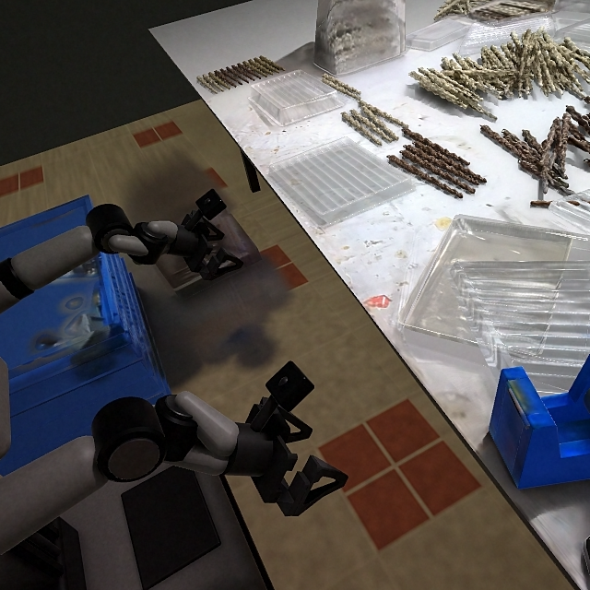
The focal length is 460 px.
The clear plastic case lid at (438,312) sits 43.1 cm from the camera.
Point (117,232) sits 72.0 cm from the camera.
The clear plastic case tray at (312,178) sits 68.7 cm from the camera.
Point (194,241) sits 83.5 cm from the camera.
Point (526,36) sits 81.3 cm from the camera.
